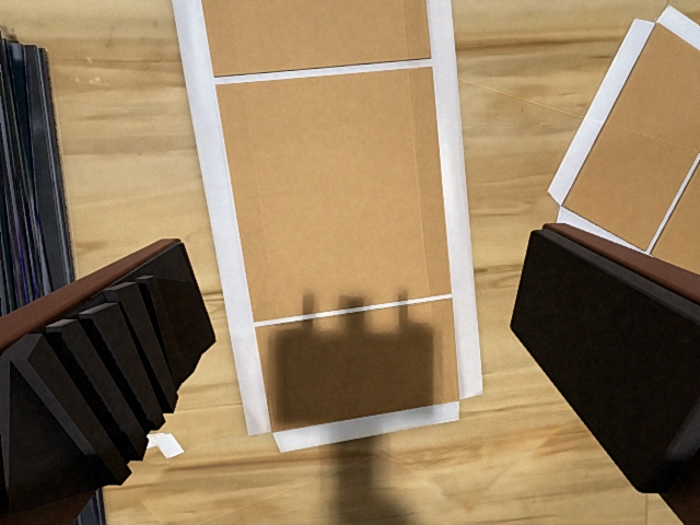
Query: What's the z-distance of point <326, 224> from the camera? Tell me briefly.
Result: 264mm or so.
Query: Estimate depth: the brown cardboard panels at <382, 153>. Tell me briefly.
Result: Looks like 262mm.
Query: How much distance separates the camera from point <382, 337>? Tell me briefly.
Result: That's 279mm.
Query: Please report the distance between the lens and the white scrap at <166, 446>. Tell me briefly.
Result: It's 275mm away.
